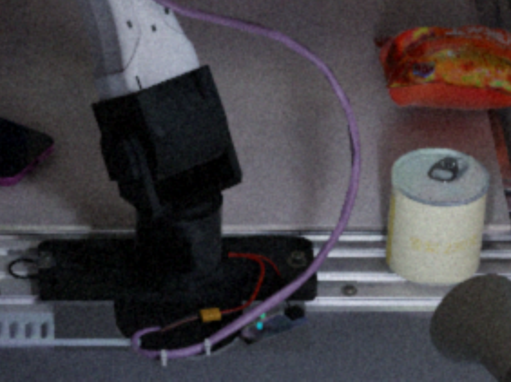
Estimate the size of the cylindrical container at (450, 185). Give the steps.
Physical size ≈ 10.0 cm
Edges: (432, 282), (442, 148)
Apparent size = √((442 - 432)² + (282 - 148)²) = 134 px
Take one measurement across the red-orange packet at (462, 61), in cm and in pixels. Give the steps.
Physical size ≈ 6.6 cm
Edges: (462, 27), (462, 108)
Apparent size = 108 - 27 = 81 px
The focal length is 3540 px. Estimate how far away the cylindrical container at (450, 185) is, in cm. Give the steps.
Depth = focal length × physical size / apparent size = 3540 × 10.0 / 134 = 264.2 cm
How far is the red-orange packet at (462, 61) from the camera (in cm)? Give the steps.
Depth = focal length × physical size / apparent size = 3540 × 6.6 / 81 = 288.4 cm
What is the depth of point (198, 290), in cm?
254.4
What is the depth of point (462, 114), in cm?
278.8
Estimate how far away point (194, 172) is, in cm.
254.1
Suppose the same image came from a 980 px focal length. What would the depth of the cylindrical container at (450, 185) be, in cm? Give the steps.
Depth = focal length × physical size / apparent size = 980 × 10.0 / 134 = 73.1 cm
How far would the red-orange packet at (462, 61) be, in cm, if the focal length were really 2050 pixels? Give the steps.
Depth = focal length × physical size / apparent size = 2050 × 6.6 / 81 = 167.0 cm
